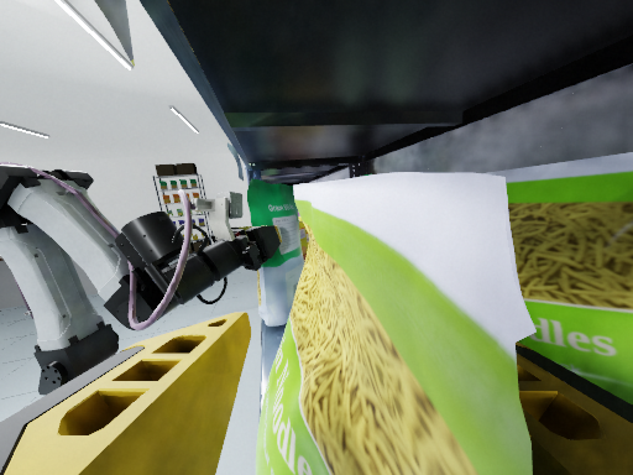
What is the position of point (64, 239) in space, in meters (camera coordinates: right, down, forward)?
(-0.344, 0.003, 0.285)

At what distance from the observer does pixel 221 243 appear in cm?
33.5

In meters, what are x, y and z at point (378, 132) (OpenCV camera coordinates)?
(0.131, -0.218, 0.436)

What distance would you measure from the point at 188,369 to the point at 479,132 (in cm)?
49.2

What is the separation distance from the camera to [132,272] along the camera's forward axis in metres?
0.285

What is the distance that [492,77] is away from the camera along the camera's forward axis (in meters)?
0.240

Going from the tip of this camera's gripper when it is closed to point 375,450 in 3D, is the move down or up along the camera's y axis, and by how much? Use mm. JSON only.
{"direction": "down", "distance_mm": 17}

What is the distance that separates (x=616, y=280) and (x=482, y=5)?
0.194 m

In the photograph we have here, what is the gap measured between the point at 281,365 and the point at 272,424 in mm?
44

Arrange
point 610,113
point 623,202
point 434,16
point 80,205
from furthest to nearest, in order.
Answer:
1. point 80,205
2. point 610,113
3. point 434,16
4. point 623,202

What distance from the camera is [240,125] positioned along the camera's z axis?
275 millimetres

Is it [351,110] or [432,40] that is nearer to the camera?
[432,40]

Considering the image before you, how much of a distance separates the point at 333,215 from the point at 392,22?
16.9 centimetres

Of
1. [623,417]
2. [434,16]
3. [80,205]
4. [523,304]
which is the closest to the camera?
[523,304]

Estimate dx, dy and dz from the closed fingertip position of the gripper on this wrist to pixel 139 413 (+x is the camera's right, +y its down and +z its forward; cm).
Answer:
(-3.6, -0.3, -5.2)

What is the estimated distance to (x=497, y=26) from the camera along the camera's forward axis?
0.160 metres

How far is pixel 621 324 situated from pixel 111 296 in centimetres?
49.4

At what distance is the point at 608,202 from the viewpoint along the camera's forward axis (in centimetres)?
12.9

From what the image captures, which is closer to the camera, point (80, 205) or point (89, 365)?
point (80, 205)

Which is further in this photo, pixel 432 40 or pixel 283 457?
pixel 432 40

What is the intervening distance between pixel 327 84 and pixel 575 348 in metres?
0.301

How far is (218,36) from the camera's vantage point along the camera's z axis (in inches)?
5.69

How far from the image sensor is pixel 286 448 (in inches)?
3.90

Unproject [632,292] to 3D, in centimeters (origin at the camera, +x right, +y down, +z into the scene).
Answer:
(18.4, 3.2, 12.2)

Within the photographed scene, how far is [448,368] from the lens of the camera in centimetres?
2.1

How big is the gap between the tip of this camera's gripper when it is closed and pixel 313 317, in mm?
60

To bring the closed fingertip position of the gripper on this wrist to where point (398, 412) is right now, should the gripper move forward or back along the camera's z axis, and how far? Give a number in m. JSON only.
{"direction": "back", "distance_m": 0.051}
